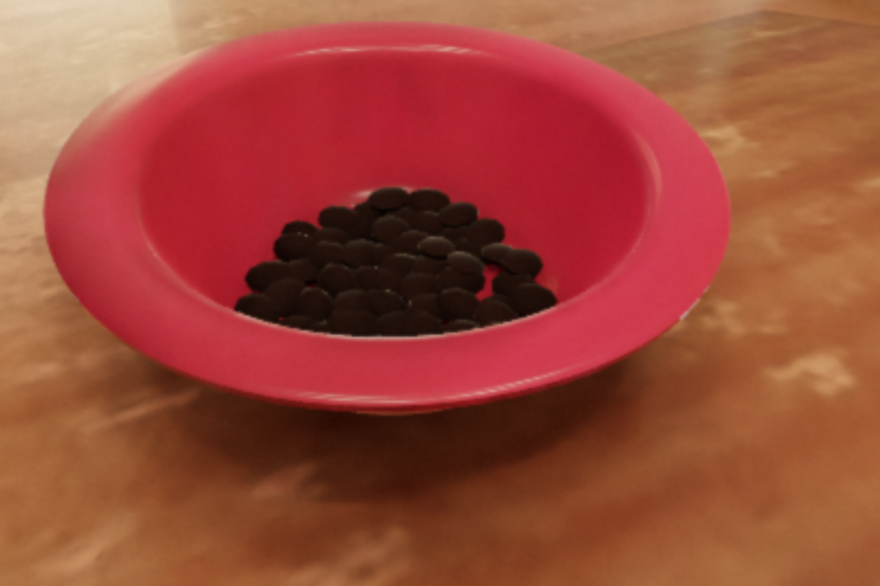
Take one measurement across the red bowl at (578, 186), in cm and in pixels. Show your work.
True span: about 14.6 cm
Opposite edges: (42, 218), (730, 218)
Span in the image = 730 - 42 = 688 px
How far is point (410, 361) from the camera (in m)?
0.141
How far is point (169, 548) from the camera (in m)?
0.160
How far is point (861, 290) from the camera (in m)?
0.232
